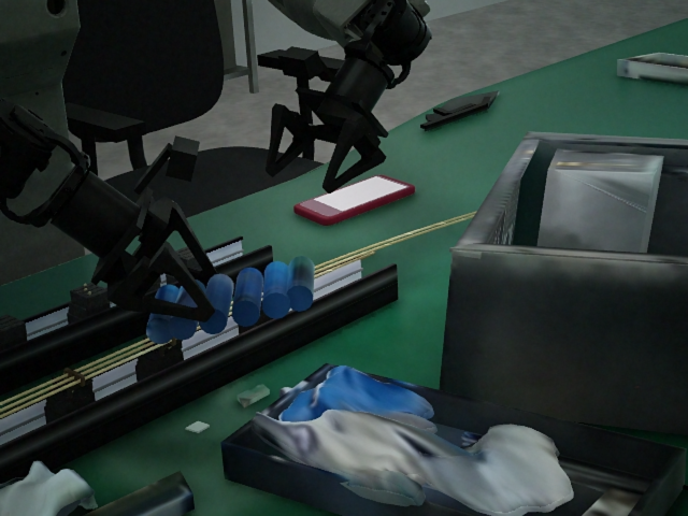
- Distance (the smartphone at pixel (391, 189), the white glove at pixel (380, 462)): 30.7 inches
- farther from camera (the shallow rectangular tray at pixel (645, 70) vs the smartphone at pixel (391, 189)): the shallow rectangular tray
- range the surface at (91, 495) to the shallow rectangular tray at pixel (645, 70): 62.1 inches
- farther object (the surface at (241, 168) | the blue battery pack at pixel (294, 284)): the surface at (241, 168)
